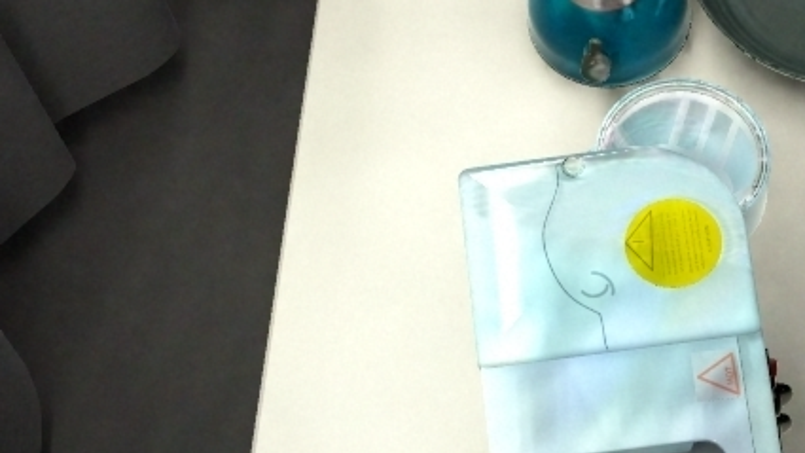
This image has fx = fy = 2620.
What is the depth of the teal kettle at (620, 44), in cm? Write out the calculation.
Actual size: about 11.2 cm
Edges: (534, 44), (683, 44)
Size in pixels = 683 - 534 = 149 px
Depth = focal length * actual size / size in pixels = 2620 * 11.2 / 149 = 196.9 cm
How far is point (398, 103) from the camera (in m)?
1.978
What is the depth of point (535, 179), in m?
1.709
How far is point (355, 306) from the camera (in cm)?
191.5
